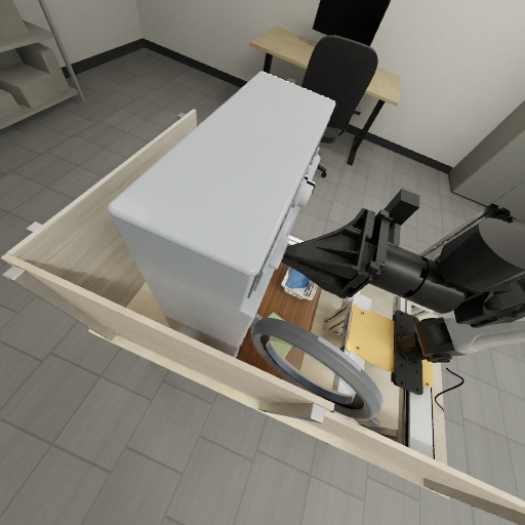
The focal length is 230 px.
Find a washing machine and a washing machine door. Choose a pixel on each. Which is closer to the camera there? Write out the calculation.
Washing machine: pixel (203, 264), depth ≈ 20.9 cm
Washing machine door: pixel (332, 366), depth ≈ 30.9 cm
Comparison: 20.9 < 30.9
Closer: washing machine
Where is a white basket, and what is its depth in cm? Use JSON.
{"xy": [313, 290], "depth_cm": 68.6}
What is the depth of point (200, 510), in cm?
105.1
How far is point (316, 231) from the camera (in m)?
2.085
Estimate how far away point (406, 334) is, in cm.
59.9
